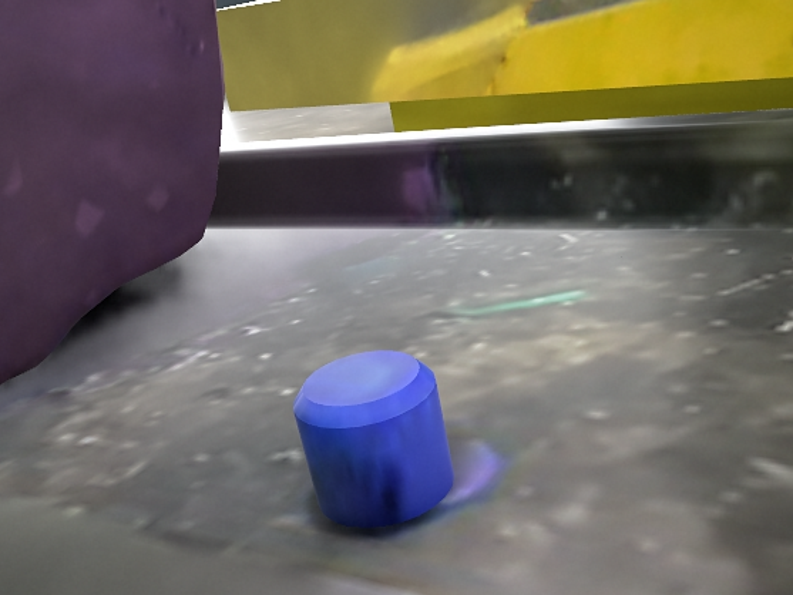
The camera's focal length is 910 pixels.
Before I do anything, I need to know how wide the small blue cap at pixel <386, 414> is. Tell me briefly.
Somewhere near 0.026 meters.
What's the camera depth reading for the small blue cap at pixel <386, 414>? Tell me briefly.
Around 0.158 meters.
